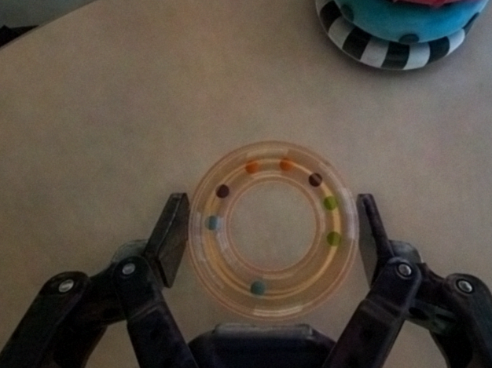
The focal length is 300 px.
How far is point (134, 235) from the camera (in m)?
0.177
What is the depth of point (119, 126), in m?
0.194
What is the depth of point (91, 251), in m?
0.174
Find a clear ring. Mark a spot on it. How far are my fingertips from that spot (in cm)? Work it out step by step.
Where the fingertips would meet: at (273, 190), depth ≈ 16.0 cm
Clear ring: at (273, 156), depth ≈ 14.4 cm
Ahead = object depth - fingertip depth = 14.4 - 16.0 = -1.6 cm
Right of the fingertips ≈ 0.1 cm
Down from the fingertips ≈ -1.8 cm
Straight-line distance = √(ahead² + right² + down²) = √((-1.6)² + 0.1² + (-1.8)²) = 2.4 cm
